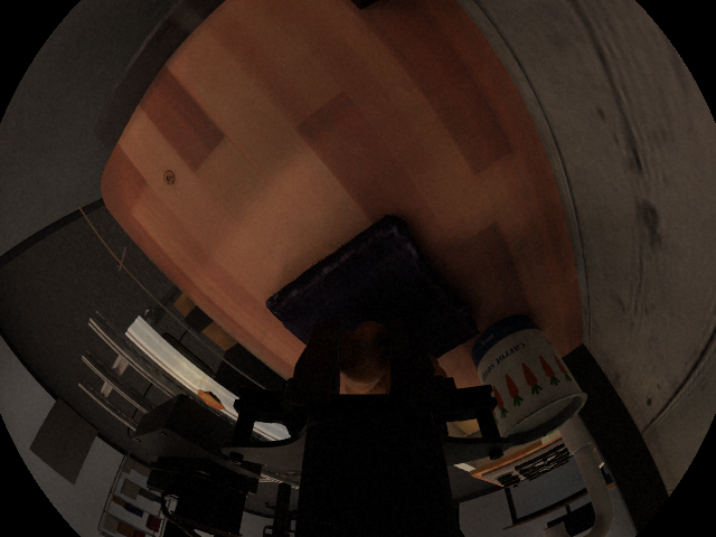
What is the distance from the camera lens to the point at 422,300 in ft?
0.477

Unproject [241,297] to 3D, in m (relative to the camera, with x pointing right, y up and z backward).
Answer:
(-0.077, -0.019, -0.164)

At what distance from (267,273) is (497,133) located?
15.2 centimetres

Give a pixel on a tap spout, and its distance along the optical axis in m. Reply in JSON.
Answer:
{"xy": [585, 455], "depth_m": 0.193}

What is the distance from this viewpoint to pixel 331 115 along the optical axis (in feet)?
0.365

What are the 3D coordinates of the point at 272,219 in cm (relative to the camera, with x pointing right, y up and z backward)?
(-4.6, 2.6, -13.8)

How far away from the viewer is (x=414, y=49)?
0.094 m

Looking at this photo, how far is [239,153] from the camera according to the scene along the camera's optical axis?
119mm

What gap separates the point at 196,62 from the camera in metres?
0.091

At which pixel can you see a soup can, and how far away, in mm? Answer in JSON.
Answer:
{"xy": [517, 375], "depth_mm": 134}

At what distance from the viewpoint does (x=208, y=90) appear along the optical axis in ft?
0.328

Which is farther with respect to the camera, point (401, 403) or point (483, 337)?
point (483, 337)

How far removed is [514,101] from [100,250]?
1282mm

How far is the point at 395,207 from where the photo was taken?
0.441 feet

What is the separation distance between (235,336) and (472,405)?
0.168 meters

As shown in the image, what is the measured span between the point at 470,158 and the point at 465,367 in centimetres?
16.5

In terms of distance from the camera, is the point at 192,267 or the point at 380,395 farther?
the point at 192,267

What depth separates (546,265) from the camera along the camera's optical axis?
0.152 meters

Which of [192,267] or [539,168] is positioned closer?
[539,168]
